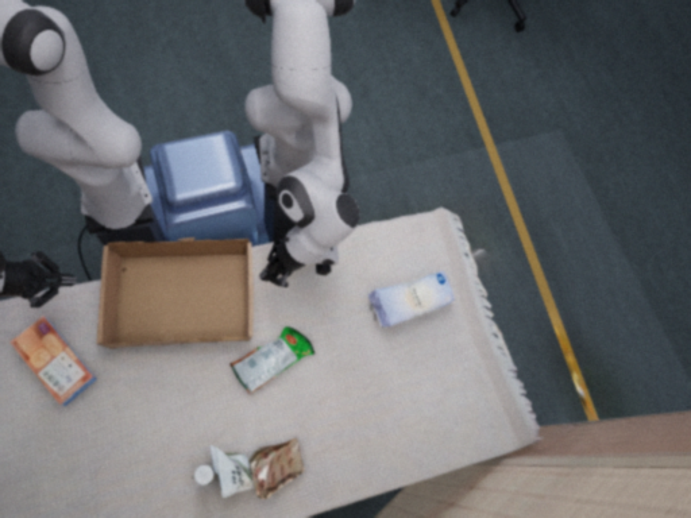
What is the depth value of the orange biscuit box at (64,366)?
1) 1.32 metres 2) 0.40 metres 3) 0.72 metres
1
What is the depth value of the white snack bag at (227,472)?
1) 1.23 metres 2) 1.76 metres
1
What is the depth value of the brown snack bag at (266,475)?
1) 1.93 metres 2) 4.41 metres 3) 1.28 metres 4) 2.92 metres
3
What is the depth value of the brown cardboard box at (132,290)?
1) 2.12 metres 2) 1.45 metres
2
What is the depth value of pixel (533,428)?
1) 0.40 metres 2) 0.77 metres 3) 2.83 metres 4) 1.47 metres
4
